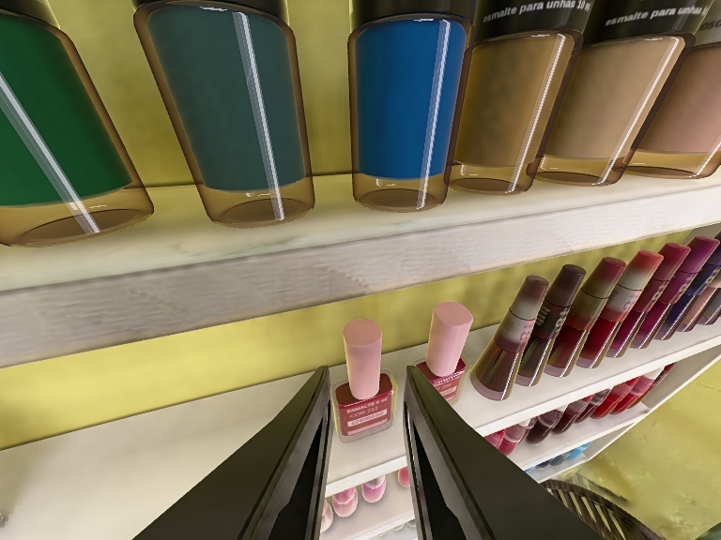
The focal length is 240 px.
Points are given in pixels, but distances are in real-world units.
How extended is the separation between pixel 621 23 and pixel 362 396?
15.8 cm

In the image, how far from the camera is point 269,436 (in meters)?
0.05

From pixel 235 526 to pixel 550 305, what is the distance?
167mm

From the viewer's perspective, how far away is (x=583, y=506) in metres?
0.58

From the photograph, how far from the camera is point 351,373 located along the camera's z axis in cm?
11.4

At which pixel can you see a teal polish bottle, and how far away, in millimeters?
(251, 153), 48 millimeters

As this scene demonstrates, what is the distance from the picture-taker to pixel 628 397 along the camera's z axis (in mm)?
260

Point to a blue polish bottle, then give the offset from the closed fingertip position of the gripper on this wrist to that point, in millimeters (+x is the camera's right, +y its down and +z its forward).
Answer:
(402, 147), offset (8, -71, -39)

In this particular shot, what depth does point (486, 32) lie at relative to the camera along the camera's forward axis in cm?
5.9

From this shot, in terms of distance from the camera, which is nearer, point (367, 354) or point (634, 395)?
point (367, 354)

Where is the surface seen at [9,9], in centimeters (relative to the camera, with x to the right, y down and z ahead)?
(-5.8, -4.3, 3.9)

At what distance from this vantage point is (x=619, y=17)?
0.06 metres

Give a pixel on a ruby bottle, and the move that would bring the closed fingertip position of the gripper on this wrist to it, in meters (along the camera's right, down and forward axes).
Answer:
(374, 412), offset (0.006, 0.035, 0.038)

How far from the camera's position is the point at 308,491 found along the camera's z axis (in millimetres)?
69

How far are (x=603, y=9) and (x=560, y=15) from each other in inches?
1.10

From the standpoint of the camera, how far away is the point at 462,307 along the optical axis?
0.12 meters

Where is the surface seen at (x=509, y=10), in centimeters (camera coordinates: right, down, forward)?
(3.4, -6.0, 5.5)

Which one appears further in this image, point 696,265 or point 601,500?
point 601,500
